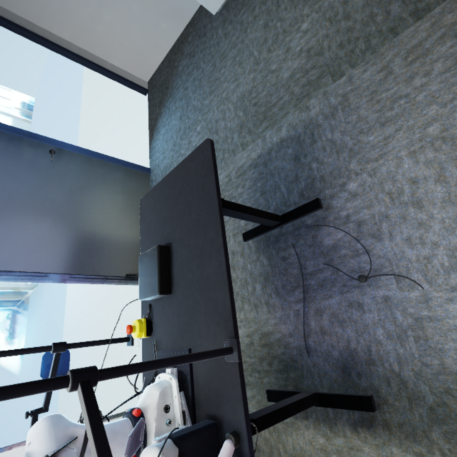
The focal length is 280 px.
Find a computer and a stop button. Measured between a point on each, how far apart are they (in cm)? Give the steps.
Computer: at (157, 264), depth ≈ 111.8 cm
Stop button: at (142, 332), depth ≈ 115.7 cm
Difference in the image plane ≈ 29.2 cm
Depth difference = 115.7 − 111.8 = 3.9 cm
Distance = √(difference in the image plane² + depth difference²) = √(29.2² + 3.9²) = 29.5 cm
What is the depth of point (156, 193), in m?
1.348
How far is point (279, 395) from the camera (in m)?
1.561
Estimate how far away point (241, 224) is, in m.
2.082
